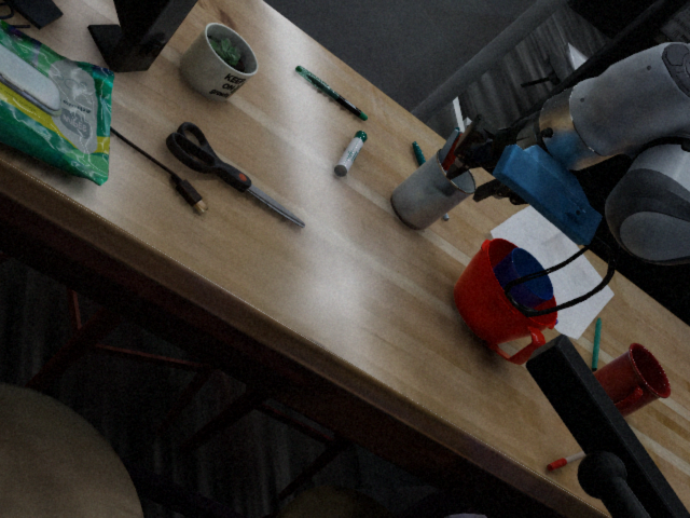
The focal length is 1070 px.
depth from camera for the spot at pixel 425,349
[m] Digits only. Answer: 1.31
Can you tell me which is farther away, the white plant pot located at 212,77 or the green wipes pack located at 28,103? Answer: white plant pot
For this photo, is the spot at pixel 212,10 or the spot at pixel 554,150 closer to the camera? Answer: spot at pixel 554,150
Depth of the spot at pixel 478,392 from the viewer, in m? Digits only. Answer: 1.34
What's the depth of the spot at pixel 119,482 in this frame, in m? Digits only. Answer: 1.28
How far is the spot at pixel 17,71 from where the picture was taken, in m? Digits only. Answer: 1.01
The spot at pixel 537,461 is how far from the camera, in m? Digits only. Answer: 1.35
How distant is the white plant pot located at 212,77 from the green wipes pack located at 28,103, in m? Digits only. Answer: 0.30
